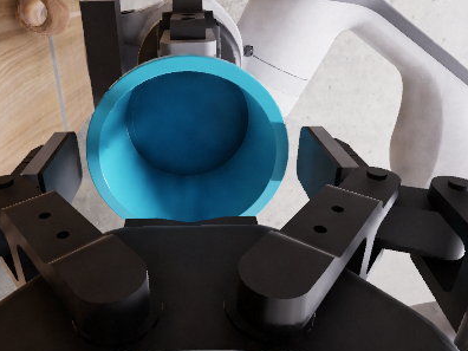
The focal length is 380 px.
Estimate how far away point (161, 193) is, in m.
0.173
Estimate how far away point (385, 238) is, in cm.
10.3
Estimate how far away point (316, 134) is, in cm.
13.3
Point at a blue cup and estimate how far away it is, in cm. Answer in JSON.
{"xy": [168, 114], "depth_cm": 17.5}
